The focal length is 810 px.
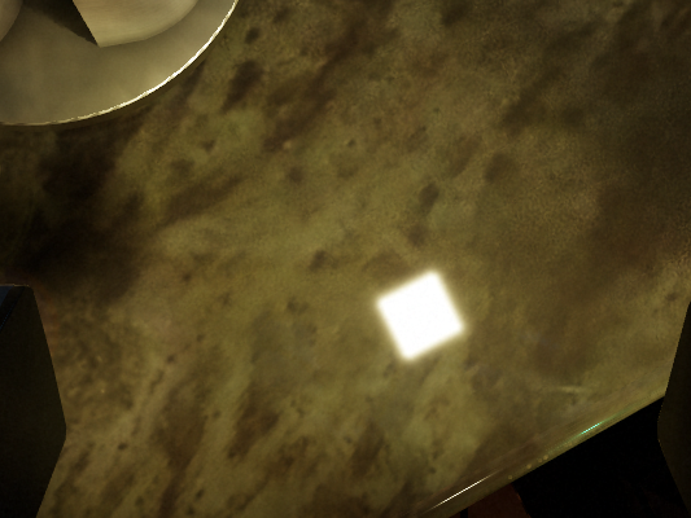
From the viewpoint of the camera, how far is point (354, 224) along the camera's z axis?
368mm

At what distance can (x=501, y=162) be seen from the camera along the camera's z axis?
379mm

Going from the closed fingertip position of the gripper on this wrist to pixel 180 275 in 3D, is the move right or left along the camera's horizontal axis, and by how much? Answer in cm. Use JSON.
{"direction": "left", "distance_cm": 7.5}

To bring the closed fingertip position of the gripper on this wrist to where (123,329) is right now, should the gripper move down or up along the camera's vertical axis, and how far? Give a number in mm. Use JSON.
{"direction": "down", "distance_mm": 23}

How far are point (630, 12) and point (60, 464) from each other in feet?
1.100

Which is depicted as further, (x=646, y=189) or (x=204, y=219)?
(x=646, y=189)

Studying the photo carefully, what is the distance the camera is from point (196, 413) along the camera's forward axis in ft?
1.180

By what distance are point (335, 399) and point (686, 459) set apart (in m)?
0.289

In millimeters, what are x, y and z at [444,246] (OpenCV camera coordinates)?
(46, -6, 376)

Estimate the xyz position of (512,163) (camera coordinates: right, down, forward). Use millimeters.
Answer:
(79, -45, 380)

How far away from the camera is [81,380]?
35.1 centimetres

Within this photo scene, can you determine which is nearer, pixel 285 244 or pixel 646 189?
pixel 285 244

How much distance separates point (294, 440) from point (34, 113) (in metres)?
0.180

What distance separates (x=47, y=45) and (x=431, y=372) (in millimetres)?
217

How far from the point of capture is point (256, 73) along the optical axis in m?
0.359

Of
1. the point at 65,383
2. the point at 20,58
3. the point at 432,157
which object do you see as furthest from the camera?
the point at 432,157

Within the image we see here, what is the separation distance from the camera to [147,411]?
1.169ft

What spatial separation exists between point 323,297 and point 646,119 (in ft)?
0.584

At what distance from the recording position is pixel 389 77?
369 mm

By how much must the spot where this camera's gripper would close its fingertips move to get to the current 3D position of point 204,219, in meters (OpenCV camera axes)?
(-0.065, -0.025, 0.259)

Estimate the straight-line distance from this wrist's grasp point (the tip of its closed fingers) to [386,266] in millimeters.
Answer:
275

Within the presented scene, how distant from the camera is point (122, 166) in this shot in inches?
13.80

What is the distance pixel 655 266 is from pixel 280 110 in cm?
19.6

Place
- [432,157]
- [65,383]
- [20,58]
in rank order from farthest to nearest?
[432,157] > [65,383] > [20,58]

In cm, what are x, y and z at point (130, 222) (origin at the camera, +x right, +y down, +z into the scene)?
(-9.4, -1.6, 35.2)

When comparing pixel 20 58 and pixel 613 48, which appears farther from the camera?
pixel 613 48

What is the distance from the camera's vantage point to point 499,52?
1.236 ft
